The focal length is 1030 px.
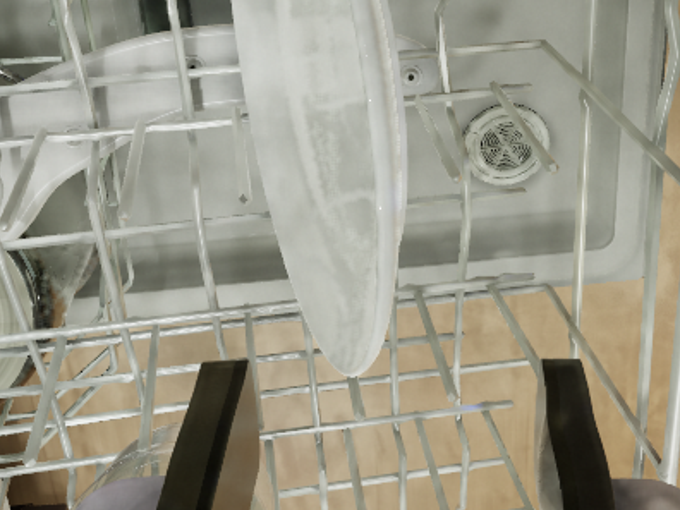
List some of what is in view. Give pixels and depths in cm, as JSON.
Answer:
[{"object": "white plate", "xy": [313, 90], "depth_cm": 35.9}]

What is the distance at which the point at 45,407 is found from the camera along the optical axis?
0.415 meters

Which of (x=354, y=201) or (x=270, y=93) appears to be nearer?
(x=354, y=201)

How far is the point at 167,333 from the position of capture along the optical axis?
0.477m

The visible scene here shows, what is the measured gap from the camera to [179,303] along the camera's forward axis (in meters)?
0.911

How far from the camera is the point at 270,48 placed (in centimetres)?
41.5

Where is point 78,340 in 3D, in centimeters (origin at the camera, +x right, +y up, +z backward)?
(-11.7, -3.8, -47.5)

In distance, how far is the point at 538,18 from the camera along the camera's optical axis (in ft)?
2.750

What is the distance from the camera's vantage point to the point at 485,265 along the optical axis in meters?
0.911

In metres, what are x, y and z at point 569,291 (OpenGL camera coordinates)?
(0.268, -0.042, -1.191)

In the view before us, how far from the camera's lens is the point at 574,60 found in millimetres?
858

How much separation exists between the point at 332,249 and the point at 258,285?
1.749 feet

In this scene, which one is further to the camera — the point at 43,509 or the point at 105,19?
the point at 43,509

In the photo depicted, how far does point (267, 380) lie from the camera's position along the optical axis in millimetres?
1214

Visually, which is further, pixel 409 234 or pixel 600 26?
pixel 409 234

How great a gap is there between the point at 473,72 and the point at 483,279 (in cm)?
42.0

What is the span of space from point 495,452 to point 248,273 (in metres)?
0.526

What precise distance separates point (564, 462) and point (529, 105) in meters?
0.766
